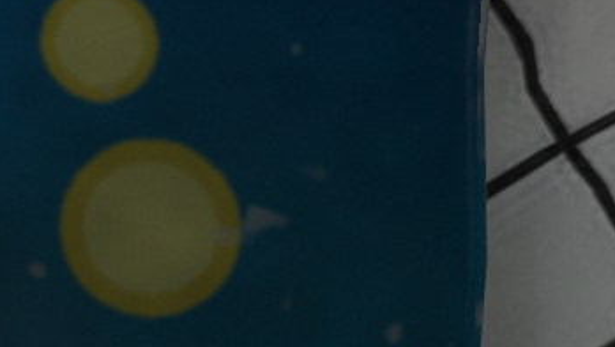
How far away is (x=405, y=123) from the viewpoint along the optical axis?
0.11m

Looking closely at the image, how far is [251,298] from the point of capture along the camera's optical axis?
0.385 feet

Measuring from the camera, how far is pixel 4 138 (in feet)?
0.38

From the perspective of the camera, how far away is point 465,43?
11.3 centimetres

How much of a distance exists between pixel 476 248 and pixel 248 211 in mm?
20

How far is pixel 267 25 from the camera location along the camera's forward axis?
0.368 feet

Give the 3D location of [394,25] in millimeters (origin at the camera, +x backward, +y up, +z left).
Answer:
(-112, 13, -7)

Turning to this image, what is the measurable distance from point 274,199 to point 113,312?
0.059ft

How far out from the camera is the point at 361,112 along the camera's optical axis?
11.4 cm

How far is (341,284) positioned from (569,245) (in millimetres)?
142

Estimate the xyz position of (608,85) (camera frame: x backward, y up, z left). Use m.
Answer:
(-0.245, 0.016, -0.056)

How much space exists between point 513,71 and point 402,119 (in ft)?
0.44

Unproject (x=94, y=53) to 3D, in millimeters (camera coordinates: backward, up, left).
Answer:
(-113, 10, 18)

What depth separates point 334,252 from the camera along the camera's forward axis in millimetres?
117

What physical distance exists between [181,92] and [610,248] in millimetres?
155

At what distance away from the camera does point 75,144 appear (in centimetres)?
11.5

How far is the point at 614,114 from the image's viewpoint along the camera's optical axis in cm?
24.7
